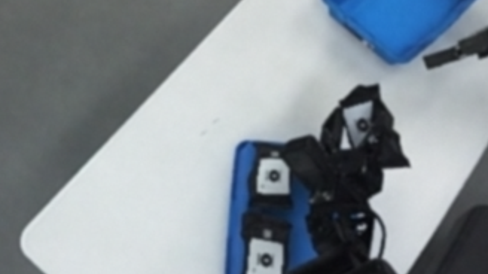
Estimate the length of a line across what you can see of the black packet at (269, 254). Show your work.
Real size ≈ 7.7 cm
Endpoints: (244, 252), (289, 256)
Size in pixels = √((289 − 244)² + (256 − 252)²) = 45 px
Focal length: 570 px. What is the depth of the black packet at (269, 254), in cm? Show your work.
Distance = focal length × real size ÷ size in pixels = 570 × 7.7 ÷ 45 = 97.5 cm
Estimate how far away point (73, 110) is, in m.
2.003
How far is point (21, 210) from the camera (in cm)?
184.4
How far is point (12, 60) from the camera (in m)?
2.087
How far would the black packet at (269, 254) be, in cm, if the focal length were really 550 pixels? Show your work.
Distance = focal length × real size ÷ size in pixels = 550 × 7.7 ÷ 45 = 94.1 cm
